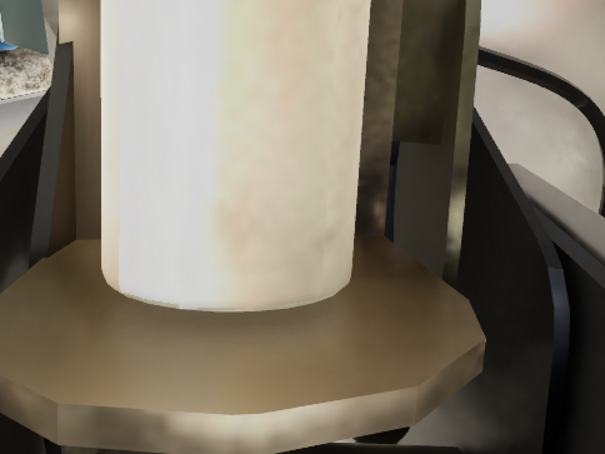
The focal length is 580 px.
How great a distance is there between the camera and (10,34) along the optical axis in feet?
0.499

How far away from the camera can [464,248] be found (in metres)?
0.069

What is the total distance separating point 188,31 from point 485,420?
5.2 cm

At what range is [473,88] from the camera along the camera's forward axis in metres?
0.054

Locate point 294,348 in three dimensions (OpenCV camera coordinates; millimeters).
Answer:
(0, 6, 30)

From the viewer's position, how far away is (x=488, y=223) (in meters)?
0.061

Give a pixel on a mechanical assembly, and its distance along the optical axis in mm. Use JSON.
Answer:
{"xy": [354, 274], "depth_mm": 44}

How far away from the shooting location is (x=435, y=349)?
0.100 feet

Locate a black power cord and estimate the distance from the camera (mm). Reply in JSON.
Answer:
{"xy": [566, 93], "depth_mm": 172}

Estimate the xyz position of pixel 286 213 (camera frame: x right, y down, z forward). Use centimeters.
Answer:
(-0.1, -0.1, 3.0)

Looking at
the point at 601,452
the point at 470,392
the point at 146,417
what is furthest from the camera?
the point at 470,392

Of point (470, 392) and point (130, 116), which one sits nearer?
point (130, 116)

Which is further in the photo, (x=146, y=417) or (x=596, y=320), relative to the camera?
(x=596, y=320)

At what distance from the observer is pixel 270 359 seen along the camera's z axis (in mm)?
29

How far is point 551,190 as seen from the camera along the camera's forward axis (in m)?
0.064

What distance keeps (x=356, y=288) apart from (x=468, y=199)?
0.032 metres

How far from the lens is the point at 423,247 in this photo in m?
0.065

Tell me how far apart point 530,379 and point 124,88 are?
1.63 inches
